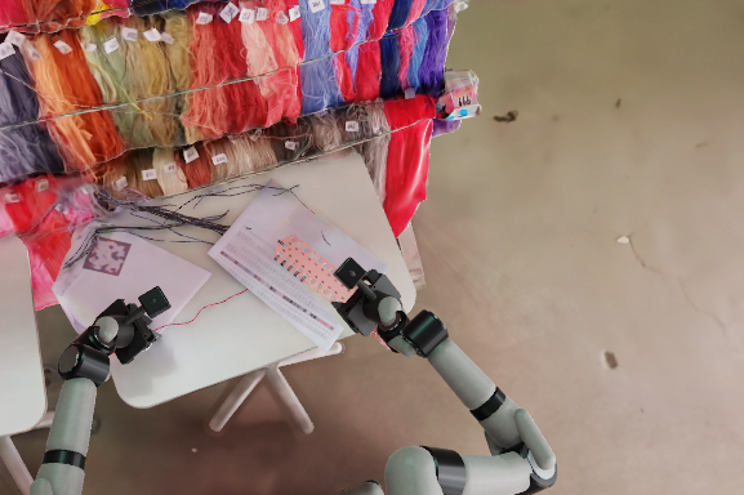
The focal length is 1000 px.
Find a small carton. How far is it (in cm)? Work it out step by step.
Pixel: (466, 97)
Edges: (459, 69), (459, 119)
Apparent span = 119 - 69 = 50 px
Actual span: about 9.6 cm
Distance from the camera = focal length * actual span / apparent span = 1000 * 9.6 / 50 = 192.0 cm
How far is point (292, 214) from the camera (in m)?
1.97
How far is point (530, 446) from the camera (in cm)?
165.7
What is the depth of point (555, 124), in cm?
312.4
